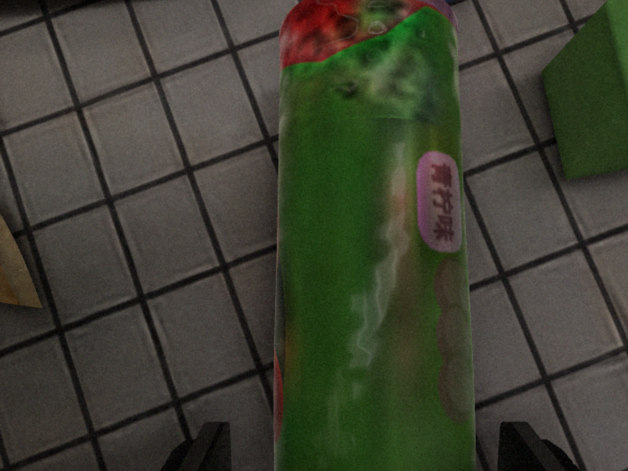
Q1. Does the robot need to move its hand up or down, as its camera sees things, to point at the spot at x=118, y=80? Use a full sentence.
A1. For the jaws to point directly at the spot at x=118, y=80, the camera frame direction is up.

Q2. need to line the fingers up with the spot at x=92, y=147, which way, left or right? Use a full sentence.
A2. Horizontally, the spot at x=92, y=147 is offset from the gripper to the left.

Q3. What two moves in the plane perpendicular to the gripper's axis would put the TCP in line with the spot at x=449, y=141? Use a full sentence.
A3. The in-plane displacement from the gripper axis to the spot at x=449, y=141 amounts to 1 in to the right and 4 in up.

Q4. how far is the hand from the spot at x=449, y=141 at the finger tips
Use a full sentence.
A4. The gap from the gripper tips to the spot at x=449, y=141 is around 4 in.

